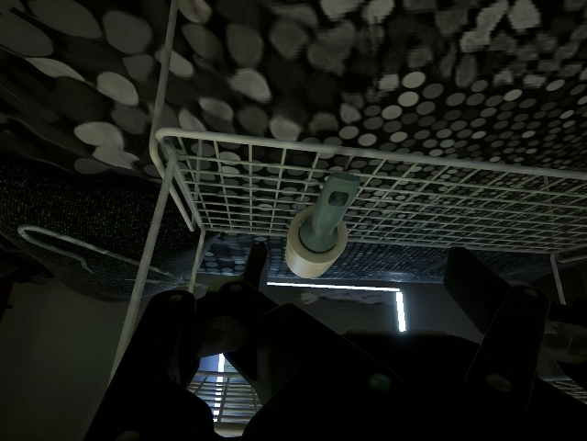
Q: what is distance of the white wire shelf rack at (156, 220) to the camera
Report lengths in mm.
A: 236 mm
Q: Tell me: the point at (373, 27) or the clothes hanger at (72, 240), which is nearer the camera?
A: the point at (373, 27)
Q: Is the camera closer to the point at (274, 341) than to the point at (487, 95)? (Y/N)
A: Y
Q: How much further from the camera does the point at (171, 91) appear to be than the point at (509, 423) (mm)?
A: 356 mm
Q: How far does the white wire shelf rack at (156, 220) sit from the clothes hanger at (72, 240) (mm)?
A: 429 mm
